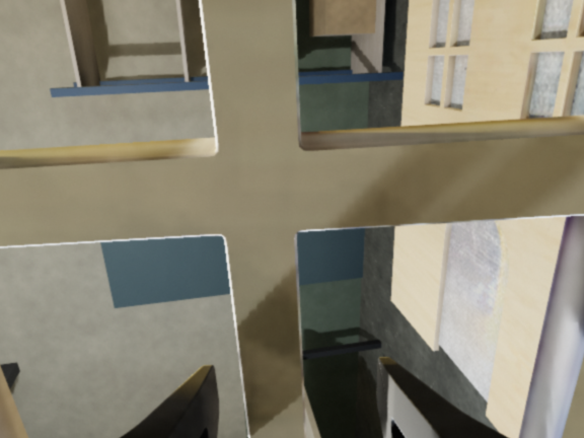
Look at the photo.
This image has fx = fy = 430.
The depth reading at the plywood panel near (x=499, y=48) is 66.4 centimetres.
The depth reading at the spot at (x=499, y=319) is 74.4 centimetres.
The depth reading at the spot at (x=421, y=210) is 7.8 centimetres.
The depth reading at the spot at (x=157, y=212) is 7.7 centimetres.
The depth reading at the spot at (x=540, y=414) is 10.8 centimetres.
